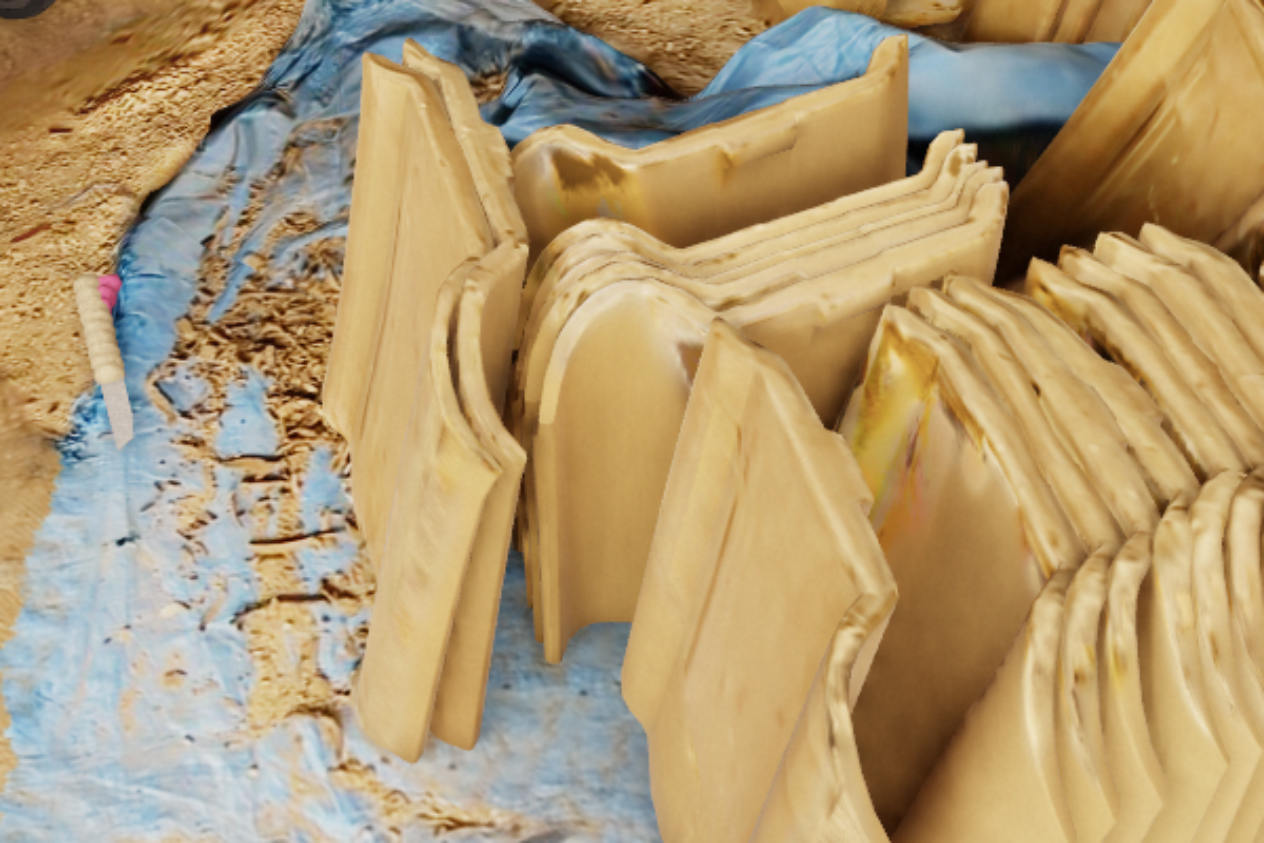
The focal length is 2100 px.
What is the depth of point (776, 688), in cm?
94.1
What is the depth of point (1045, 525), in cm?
86.5
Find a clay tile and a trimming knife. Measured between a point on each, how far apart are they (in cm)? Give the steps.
Clay tile: at (432, 203), depth ≈ 105.5 cm
Trimming knife: at (87, 287), depth ≈ 143.2 cm
Offset across the image ≈ 22.4 cm
Depth offset = 143.2 - 105.5 = 37.7 cm
Total distance = sqrt(offset across the image^2 + depth offset^2) = sqrt(22.4^2 + 37.7^2) = 43.9 cm
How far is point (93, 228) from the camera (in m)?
1.510
